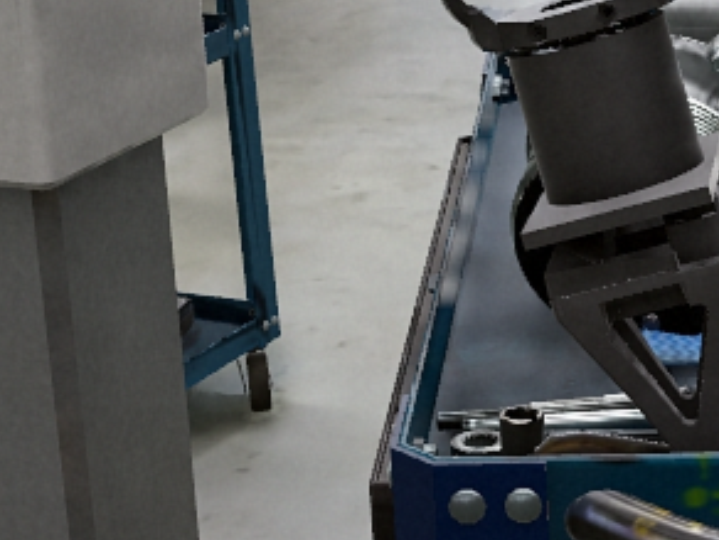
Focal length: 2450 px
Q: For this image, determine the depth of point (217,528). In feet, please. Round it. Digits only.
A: 9
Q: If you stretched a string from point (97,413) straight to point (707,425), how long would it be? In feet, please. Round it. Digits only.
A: 2
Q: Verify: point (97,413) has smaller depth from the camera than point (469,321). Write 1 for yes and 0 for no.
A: 0
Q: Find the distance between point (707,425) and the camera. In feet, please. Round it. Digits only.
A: 3
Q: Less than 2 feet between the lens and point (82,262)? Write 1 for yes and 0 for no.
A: 0
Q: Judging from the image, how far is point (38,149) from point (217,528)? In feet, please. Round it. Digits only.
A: 5
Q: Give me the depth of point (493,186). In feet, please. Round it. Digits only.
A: 4
